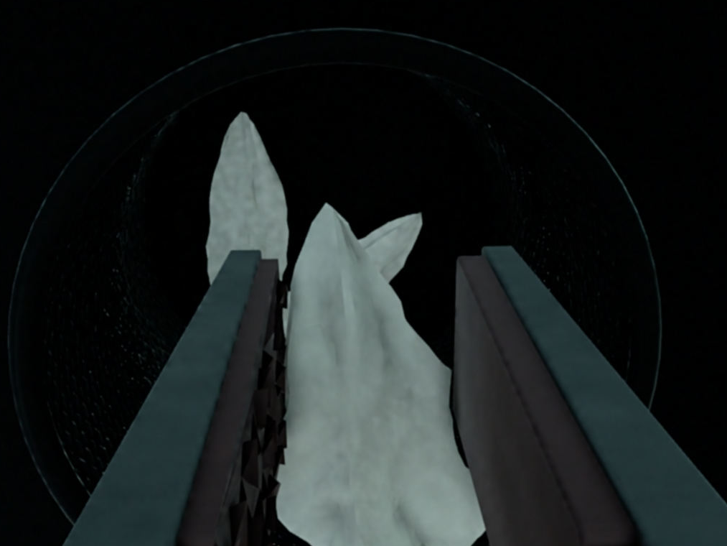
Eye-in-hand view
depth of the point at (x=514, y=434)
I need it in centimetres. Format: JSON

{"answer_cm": 6.6}

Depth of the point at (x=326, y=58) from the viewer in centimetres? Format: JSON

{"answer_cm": 11.1}

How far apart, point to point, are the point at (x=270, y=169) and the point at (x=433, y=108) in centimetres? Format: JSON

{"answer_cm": 4.0}

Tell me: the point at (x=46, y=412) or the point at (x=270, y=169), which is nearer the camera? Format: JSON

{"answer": "point at (x=46, y=412)"}

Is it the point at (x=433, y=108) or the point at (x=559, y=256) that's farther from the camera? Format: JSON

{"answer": "point at (x=433, y=108)"}

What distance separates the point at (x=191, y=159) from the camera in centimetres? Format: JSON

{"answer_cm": 20.2}

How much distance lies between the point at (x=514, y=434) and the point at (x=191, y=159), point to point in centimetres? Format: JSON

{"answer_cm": 15.0}

